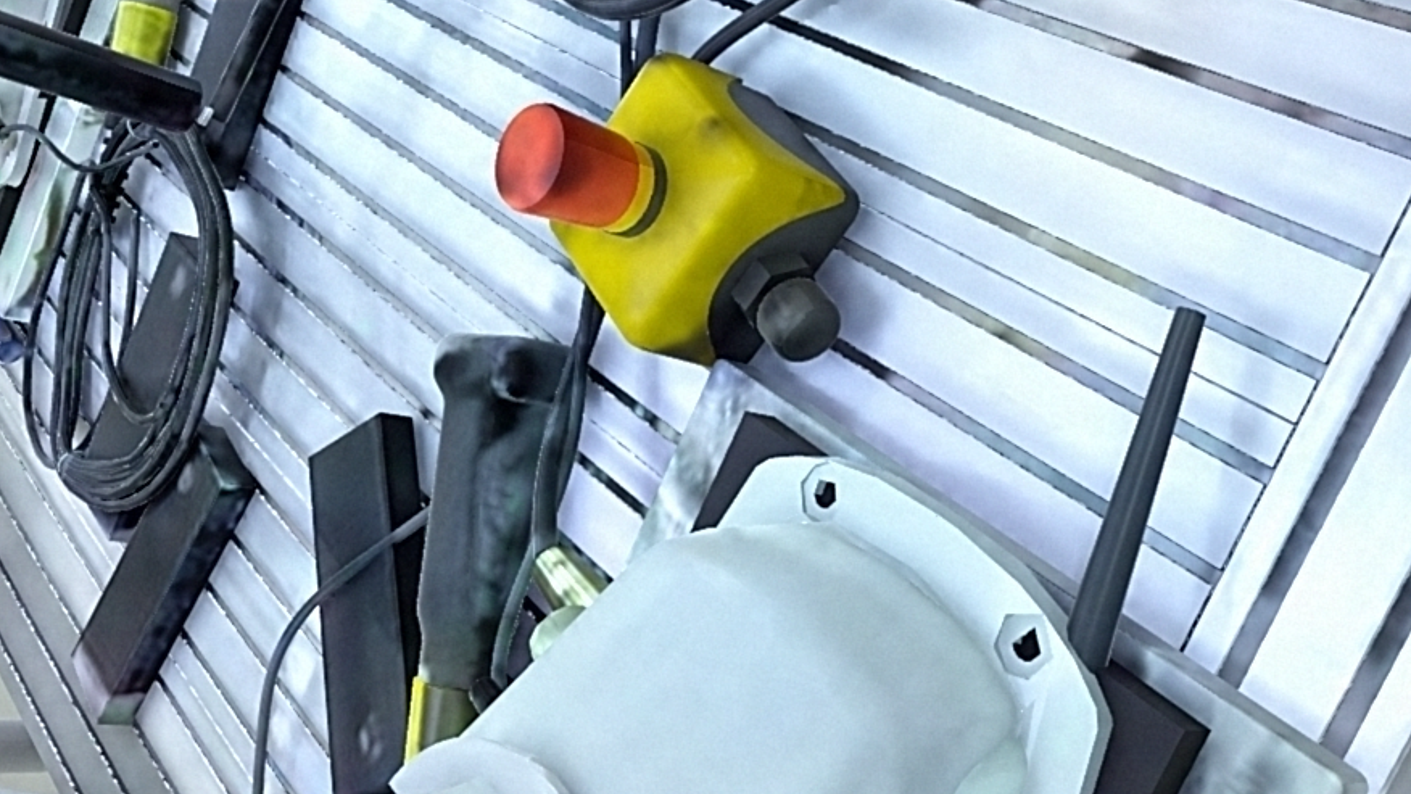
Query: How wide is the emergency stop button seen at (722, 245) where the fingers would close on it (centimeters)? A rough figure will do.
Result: 11 centimeters
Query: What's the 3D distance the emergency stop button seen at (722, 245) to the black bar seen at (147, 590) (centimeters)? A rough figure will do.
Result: 43 centimeters
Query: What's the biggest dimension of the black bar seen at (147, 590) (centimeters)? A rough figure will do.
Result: 16 centimeters
